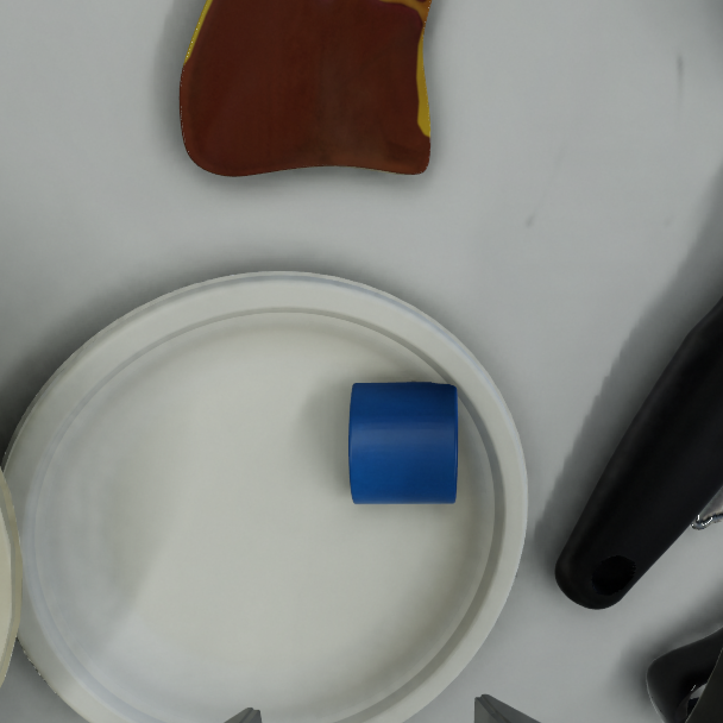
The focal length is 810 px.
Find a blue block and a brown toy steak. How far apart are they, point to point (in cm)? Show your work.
Blue block: at (403, 426), depth ~ 21.8 cm
Brown toy steak: at (262, 79), depth ~ 19.9 cm
Gap across the image ~ 9.4 cm
Depth gap = 21.8 - 19.9 = 1.9 cm
Straight-line distance = sqrt(gap across the image**2 + depth gap**2) = sqrt(9.4**2 + 1.9**2) = 9.6 cm
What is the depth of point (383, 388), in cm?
22.6
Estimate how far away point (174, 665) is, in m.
0.24
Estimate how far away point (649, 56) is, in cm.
22.9
